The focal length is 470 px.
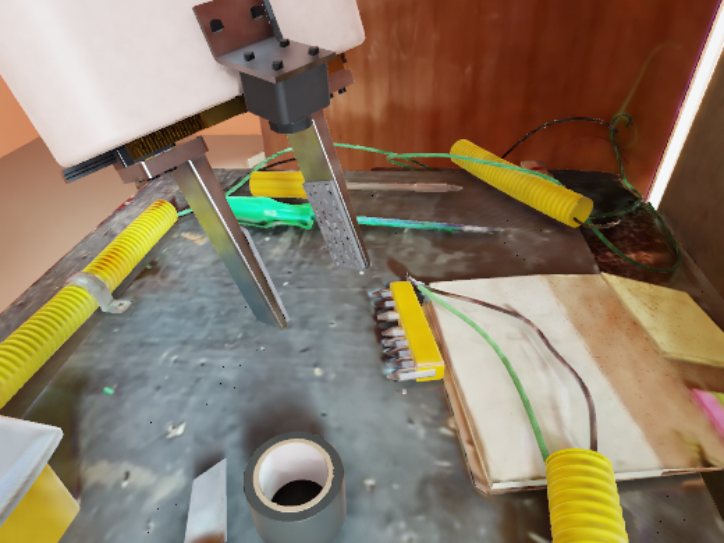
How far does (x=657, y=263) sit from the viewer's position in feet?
1.619

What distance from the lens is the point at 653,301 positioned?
31.8cm

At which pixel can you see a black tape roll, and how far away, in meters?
[288, 533], 0.167 meters

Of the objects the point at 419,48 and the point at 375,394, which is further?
the point at 419,48

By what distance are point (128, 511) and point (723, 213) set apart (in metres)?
0.529

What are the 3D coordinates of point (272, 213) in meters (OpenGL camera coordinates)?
(-0.076, 0.046, -0.385)

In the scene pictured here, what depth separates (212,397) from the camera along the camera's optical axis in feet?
0.810

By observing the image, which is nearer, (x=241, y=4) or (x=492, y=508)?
(x=241, y=4)

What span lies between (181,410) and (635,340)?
255 millimetres

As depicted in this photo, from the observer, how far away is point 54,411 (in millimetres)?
239

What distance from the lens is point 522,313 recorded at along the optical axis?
29.0 cm

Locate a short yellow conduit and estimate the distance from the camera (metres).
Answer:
[515,180], 0.418 metres

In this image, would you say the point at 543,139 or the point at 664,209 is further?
the point at 543,139

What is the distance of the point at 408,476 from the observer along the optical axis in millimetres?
209

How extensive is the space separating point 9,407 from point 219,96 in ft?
0.691

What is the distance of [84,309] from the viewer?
288mm

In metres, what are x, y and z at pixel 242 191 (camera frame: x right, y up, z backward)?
(-0.120, 0.078, -0.462)

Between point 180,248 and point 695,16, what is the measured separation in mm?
601

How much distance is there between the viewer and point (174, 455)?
217mm
